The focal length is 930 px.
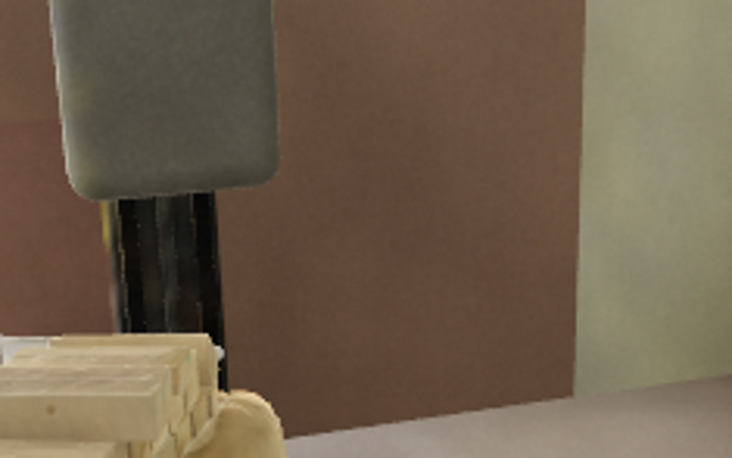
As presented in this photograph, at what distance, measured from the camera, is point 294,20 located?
3.636ft

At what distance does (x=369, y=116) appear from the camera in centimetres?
116.1

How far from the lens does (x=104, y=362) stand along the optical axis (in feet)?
0.75

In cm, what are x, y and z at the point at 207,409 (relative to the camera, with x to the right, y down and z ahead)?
(-4.7, 5.3, 26.9)

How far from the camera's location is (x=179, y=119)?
2.310ft

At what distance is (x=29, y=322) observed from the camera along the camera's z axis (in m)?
1.04

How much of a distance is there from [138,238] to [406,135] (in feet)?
1.47

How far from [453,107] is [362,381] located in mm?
363

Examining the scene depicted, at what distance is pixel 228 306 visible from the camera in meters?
1.13

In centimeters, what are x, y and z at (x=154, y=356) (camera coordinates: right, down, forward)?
(-5.5, 3.3, 23.5)

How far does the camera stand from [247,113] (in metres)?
0.72

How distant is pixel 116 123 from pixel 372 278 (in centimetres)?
56.2

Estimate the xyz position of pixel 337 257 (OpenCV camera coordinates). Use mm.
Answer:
(-37, 36, 1174)

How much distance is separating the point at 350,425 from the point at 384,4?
52.7cm

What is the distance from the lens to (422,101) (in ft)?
3.89

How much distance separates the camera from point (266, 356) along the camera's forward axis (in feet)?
3.80
